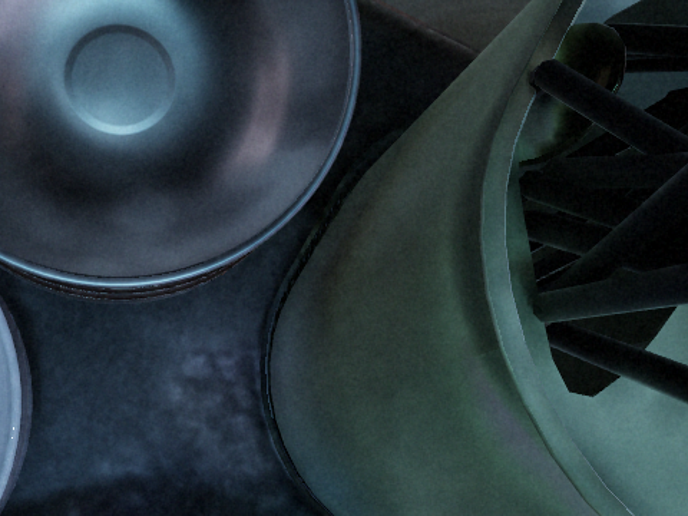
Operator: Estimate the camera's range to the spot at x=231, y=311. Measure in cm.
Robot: 41.1 cm
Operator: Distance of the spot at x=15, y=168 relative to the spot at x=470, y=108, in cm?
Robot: 17.1 cm
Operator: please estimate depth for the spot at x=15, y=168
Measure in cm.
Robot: 32.9 cm
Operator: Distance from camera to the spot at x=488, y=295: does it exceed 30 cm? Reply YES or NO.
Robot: NO
